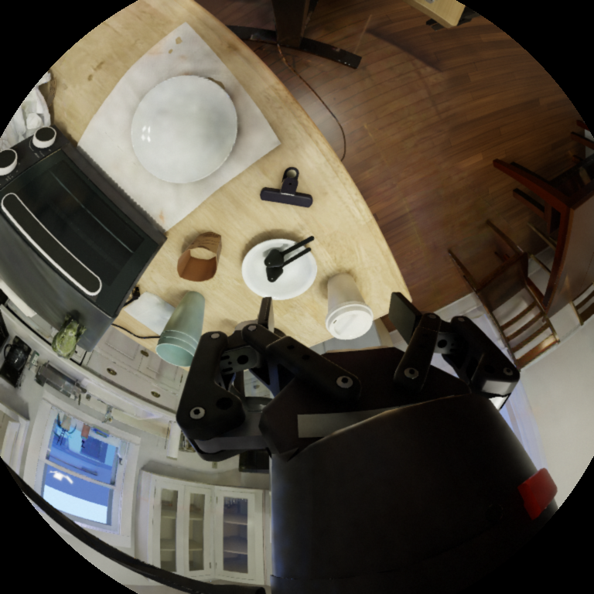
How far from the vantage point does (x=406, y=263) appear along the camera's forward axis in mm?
1577

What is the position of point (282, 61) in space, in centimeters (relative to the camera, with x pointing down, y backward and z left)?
(-110.1, -68.3, 6.7)

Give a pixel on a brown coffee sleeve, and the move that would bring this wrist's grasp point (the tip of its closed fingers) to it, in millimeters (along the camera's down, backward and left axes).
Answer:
[209, 239], offset (-102, -202, 176)

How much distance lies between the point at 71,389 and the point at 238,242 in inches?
66.37

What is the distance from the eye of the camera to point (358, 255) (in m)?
0.444

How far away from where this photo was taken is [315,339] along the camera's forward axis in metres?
0.647

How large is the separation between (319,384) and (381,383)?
0.081 ft

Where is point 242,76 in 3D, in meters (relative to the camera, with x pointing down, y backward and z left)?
(-0.304, -0.212, 0.075)

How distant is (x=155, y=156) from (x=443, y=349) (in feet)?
1.407

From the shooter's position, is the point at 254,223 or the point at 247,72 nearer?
the point at 247,72

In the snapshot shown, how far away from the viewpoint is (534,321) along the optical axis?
102.2 centimetres

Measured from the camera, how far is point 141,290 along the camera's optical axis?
49.2 centimetres

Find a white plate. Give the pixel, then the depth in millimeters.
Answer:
(198,122), 249 millimeters

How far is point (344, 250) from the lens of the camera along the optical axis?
434mm

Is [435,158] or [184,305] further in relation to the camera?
[435,158]

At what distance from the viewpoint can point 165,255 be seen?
0.425m

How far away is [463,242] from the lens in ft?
4.684

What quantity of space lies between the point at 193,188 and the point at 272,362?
13.94 inches

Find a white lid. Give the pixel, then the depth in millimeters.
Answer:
(346, 315), 399 millimeters

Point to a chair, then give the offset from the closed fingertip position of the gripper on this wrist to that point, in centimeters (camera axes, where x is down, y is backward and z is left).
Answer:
(498, 284), offset (-8.5, -94.0, -129.0)

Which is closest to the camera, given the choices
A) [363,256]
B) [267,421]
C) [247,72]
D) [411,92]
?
[267,421]
